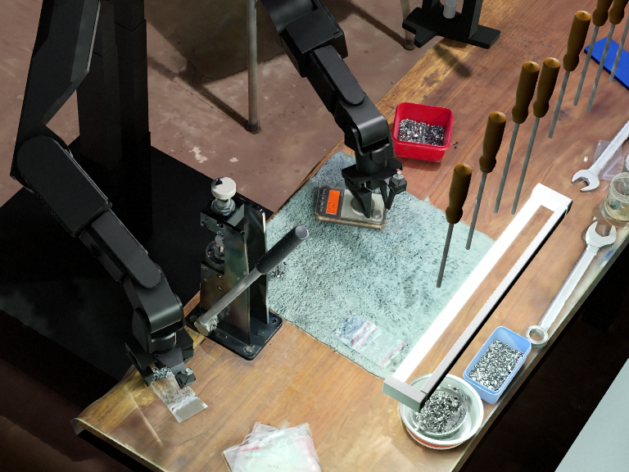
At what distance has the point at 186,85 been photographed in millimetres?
4176

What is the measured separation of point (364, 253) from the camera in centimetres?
284.0

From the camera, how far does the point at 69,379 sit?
3.373m

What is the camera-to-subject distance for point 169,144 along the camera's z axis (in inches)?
158.51

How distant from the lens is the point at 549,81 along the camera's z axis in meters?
1.866

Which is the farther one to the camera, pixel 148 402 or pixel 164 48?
pixel 164 48

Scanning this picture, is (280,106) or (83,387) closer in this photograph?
(83,387)

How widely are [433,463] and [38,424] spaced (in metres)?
1.213

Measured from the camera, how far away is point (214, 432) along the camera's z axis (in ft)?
8.420

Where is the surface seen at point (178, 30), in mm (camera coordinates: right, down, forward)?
(-396, -596, 4319)

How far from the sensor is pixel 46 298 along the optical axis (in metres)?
3.369

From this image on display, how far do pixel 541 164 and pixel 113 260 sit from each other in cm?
99.6

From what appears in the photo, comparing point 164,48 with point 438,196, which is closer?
point 438,196

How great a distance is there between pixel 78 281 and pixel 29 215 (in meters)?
0.235

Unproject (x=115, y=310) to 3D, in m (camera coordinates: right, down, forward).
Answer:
(-0.451, 0.167, 3.361)

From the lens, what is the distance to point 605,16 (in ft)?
6.407

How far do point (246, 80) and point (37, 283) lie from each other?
1.072 metres
